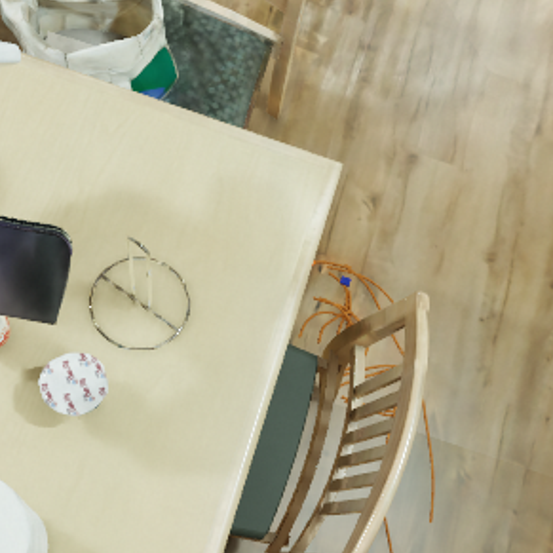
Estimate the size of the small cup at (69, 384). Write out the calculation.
Real size ≈ 9.3 cm
Edge pixels: (41, 392), (106, 376)
Size in pixels = √((106 - 41)² + (392 - 376)²) = 67 px
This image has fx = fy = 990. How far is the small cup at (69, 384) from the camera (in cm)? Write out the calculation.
Depth = focal length · real size / size in pixels = 990 · 9.3 / 67 = 137.4 cm
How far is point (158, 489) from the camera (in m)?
1.521
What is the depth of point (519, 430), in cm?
249.7
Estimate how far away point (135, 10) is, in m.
1.901
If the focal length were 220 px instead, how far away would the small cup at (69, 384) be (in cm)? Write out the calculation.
Depth = focal length · real size / size in pixels = 220 · 9.3 / 67 = 30.5 cm
